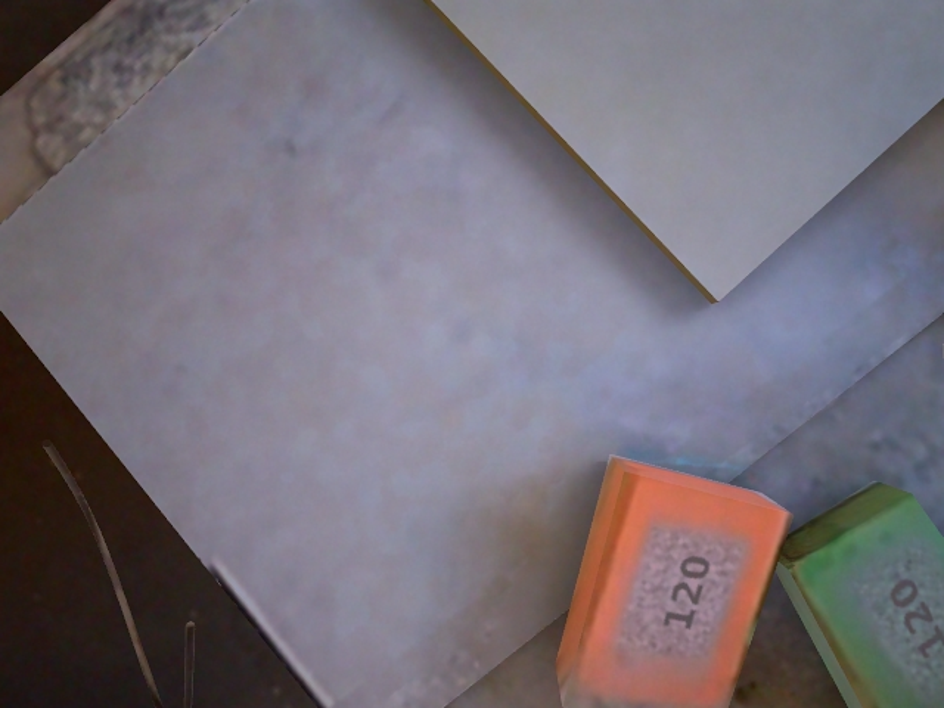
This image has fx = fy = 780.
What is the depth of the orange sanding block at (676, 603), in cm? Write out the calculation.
Physical span ≈ 6.9 cm
Edges: (578, 578), (756, 624)
Span in the image = √((756 - 578)² + (624 - 578)²) = 184 px
Depth = focal length · physical span / span in the image = 780 · 6.9 / 184 = 29.2 cm
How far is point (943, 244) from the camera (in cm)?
31.8
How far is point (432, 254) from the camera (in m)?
0.34
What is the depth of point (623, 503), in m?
0.29
